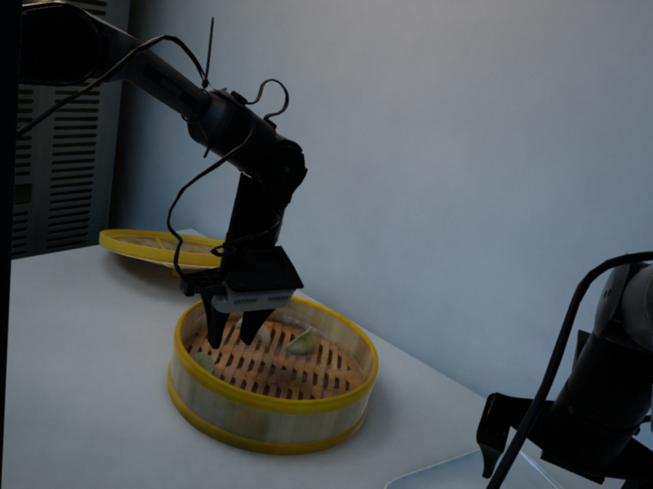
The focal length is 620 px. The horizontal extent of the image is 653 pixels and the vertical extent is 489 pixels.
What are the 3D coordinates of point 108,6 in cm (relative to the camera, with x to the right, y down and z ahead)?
(-38.3, -42.0, 108.3)

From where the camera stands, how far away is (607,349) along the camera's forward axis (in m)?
0.41

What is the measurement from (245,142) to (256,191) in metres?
0.09

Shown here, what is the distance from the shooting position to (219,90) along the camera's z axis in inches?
23.71

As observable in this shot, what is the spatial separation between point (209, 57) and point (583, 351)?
1.381ft

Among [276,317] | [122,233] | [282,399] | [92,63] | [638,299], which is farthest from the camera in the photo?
[122,233]

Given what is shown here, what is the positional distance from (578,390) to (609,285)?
0.09 meters

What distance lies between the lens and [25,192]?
3.648 ft

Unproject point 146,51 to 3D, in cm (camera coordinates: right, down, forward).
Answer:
(-15.3, -16.5, 52.6)

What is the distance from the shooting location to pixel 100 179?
1214mm

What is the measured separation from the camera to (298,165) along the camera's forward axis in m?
0.66

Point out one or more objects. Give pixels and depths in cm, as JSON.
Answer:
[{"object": "green dumpling", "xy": [307, 339], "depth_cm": 83.9}, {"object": "bamboo steamer basket", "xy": [244, 431], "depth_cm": 67.4}]

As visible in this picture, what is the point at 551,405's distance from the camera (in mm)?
514

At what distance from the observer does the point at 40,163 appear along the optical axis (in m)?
1.10

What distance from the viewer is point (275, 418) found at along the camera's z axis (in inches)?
26.21

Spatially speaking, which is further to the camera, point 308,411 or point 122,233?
point 122,233

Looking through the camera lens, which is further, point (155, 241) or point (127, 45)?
point (155, 241)

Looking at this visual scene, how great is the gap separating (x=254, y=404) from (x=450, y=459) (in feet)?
0.79
